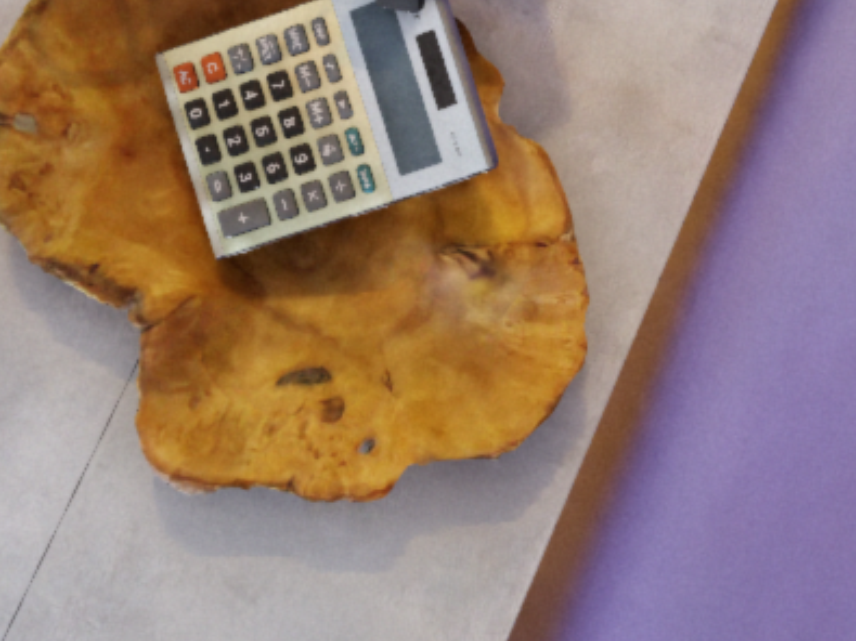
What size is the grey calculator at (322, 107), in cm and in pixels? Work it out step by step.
True size ~ 14.1 cm
Edge pixels: (184, 152), (467, 61)
Apparent size = sqrt((467 - 184)**2 + (152 - 61)**2) = 297 px
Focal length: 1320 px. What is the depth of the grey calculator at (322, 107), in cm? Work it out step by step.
Depth = focal length * true size / apparent size = 1320 * 14.1 / 297 = 62.7 cm
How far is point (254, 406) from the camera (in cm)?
61.8
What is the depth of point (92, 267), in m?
0.598
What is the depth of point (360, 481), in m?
0.602
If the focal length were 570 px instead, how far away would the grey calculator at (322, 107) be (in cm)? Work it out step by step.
Depth = focal length * true size / apparent size = 570 * 14.1 / 297 = 27.1 cm
